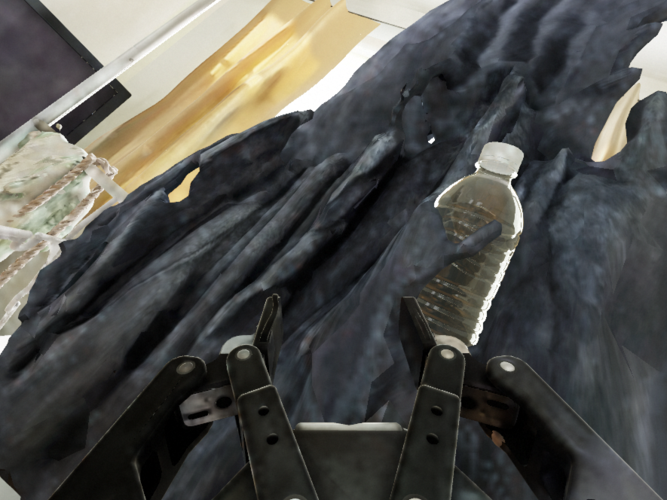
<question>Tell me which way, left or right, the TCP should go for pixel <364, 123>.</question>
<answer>Right, judging by the image.</answer>
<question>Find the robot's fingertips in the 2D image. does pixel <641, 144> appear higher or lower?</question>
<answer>Pixel <641, 144> is higher in the 2D image.</answer>
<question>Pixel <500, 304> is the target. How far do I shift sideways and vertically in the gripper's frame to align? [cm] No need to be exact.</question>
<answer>Move 11 centimetres to the right and 3 centimetres down.</answer>
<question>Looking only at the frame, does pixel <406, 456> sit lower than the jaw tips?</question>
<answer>Yes.</answer>
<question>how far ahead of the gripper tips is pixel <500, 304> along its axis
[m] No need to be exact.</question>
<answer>About 0.05 metres along the axis.</answer>
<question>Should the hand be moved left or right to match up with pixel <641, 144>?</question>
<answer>Right.</answer>
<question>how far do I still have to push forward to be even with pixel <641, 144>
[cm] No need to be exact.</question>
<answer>Still 10 centimetres.</answer>
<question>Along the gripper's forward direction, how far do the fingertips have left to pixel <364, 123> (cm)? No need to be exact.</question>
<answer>34 centimetres along the approach axis.</answer>
